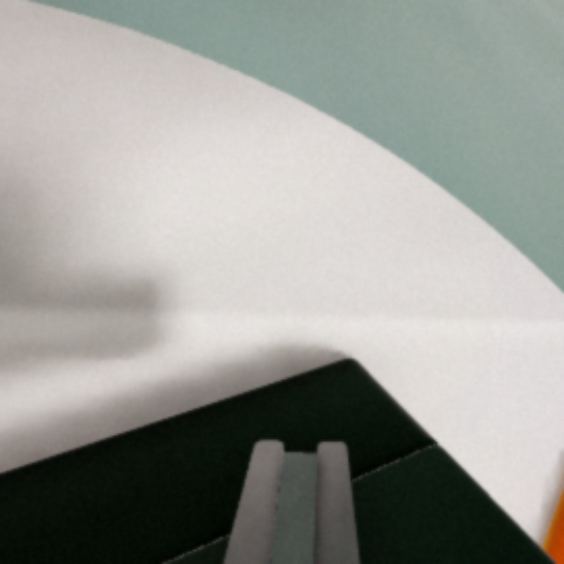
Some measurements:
Quick one: depth of the spot at pixel (378, 390)? Tell me briefly.

Somewhere near 13.4cm.

Given 8cm, is the spot at pixel (139, 486) nearer the camera than that? Answer yes or no.

no

What's the camera's distance to the spot at pixel (237, 399)? Tell me briefly.

Approximately 13.5cm.

How far is the spot at pixel (123, 506) to the spot at pixel (378, 390)? Answer in a sentence.

I'd say 6.2cm.

The spot at pixel (235, 457) is how far from the camera? Tell me briefly.

11.8cm or so.

I'd like the distance from the camera to the spot at pixel (247, 448). Tell me briefly.

Roughly 12.0cm from the viewpoint.

Report the point-to-point distance between the spot at pixel (529, 550) and the spot at pixel (237, 399). Answer in a sentence.

It's about 7.1cm.

